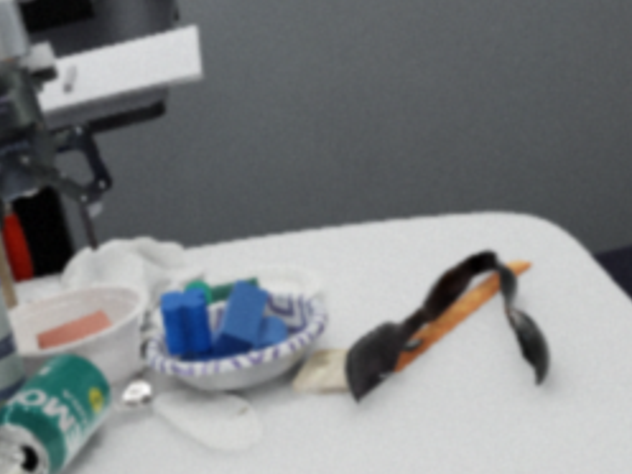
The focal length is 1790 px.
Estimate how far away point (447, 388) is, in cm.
132.6
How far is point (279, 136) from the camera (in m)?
3.34
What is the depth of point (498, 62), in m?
3.29
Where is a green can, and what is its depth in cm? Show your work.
Location: (70, 411)
Endpoints: (15, 393), (81, 447)
Apparent size = √((81 - 15)² + (447 - 393)²) = 85 px
Actual size ≈ 6.5 cm
Distance = focal length × actual size / apparent size = 1790 × 6.5 / 85 = 136.9 cm
